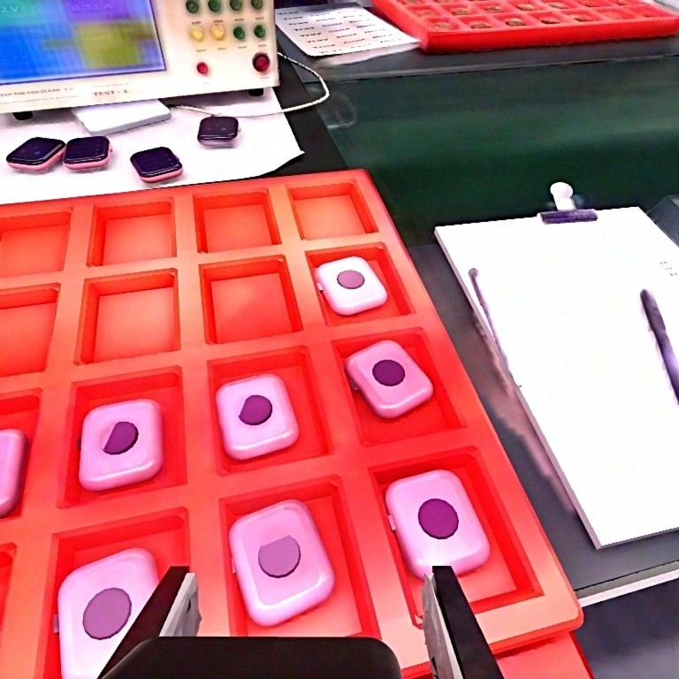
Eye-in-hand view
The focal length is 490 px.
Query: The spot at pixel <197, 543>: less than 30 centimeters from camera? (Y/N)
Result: Y
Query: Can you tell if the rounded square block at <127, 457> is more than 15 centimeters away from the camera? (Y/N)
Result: Y
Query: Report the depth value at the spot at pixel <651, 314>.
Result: About 37.9 centimeters
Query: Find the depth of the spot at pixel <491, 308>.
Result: About 38.0 centimeters
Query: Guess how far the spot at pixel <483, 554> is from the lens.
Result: About 21.0 centimeters
